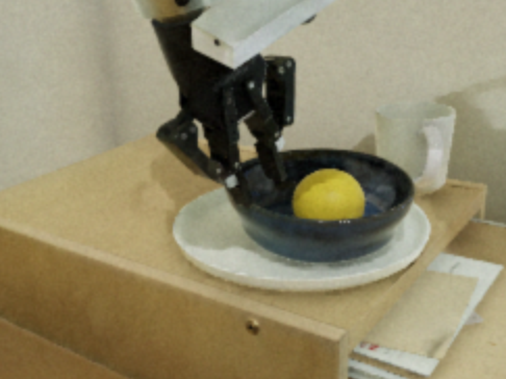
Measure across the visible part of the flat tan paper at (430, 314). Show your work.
Actual size: about 6.2 cm
Endpoints: (397, 299), (458, 327)
Size in pixels = sqrt((458 - 397)^2 + (327 - 299)^2) = 67 px
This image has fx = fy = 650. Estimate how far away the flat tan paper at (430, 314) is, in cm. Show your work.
Distance = focal length * actual size / size in pixels = 650 * 6.2 / 67 = 60.1 cm
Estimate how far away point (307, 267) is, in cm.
61.1
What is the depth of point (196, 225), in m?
0.715
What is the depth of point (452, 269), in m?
0.667
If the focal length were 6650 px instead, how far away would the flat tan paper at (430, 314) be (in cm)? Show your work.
Distance = focal length * actual size / size in pixels = 6650 * 6.2 / 67 = 615.4 cm
